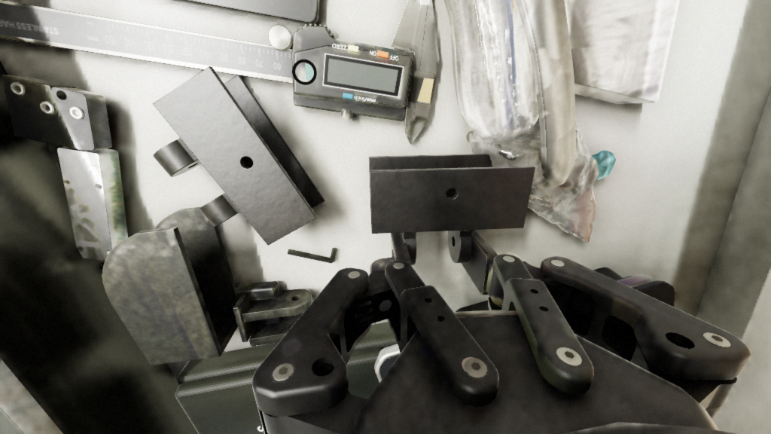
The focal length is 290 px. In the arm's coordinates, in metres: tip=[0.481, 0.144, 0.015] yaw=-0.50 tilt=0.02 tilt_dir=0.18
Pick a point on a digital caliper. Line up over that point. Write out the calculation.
Digital caliper: at (313, 65)
Spot straight below the gripper: (424, 228)
Error right in the image ≈ -0.061 m
Error up in the image ≈ 0.094 m
Image right, in the arm's axes = (cos(yaw), sin(yaw)) = (cos(-0.50), sin(-0.50)) = (0.878, -0.479)
Image up, in the arm's axes = (-sin(yaw), cos(yaw)) = (0.479, 0.878)
Move = error right × image right + error up × image up = -0.061 × (0.878, -0.479) + 0.094 × (0.479, 0.878) = (-0.009, 0.112) m
Target = tip + move = (0.481, 0.144) + (-0.009, 0.112) = (0.472, 0.256) m
Distance to move = √((-0.009)² + 0.112²) = 0.112 m
Lined up before the move (within 0.02 m)? 0.112 ≥ 0.02, so no
